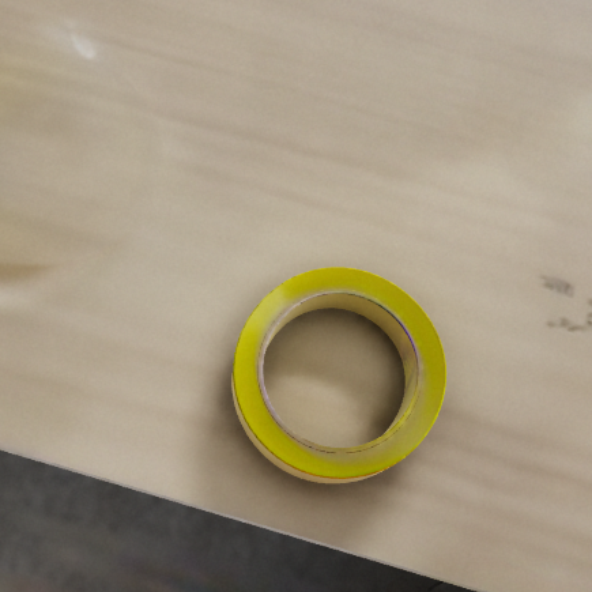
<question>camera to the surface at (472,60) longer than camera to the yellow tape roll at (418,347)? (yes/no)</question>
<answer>Yes.</answer>
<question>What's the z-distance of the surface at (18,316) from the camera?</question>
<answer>47.1 cm.</answer>
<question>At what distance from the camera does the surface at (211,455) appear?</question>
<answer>46.2 cm.</answer>
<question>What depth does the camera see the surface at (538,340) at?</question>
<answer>49.1 cm.</answer>
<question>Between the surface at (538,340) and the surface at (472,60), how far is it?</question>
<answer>17.2 cm.</answer>
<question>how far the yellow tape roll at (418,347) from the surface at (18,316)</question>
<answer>21.2 cm.</answer>
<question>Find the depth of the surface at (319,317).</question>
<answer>48.4 cm.</answer>
